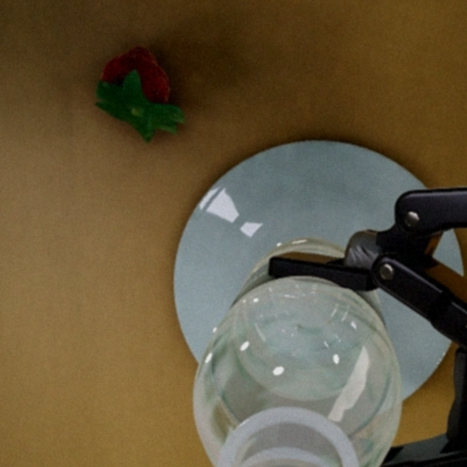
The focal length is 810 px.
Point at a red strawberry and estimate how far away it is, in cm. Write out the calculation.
Pixel: (136, 93)
Edges: (111, 59), (155, 127)
Size in pixels = √((155 - 111)² + (127 - 59)²) = 81 px
Actual size ≈ 4.0 cm
Depth = focal length · actual size / size in pixels = 810 · 4.0 / 81 = 40.0 cm
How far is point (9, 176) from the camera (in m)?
0.434
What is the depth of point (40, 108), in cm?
42.8
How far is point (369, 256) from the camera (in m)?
0.263
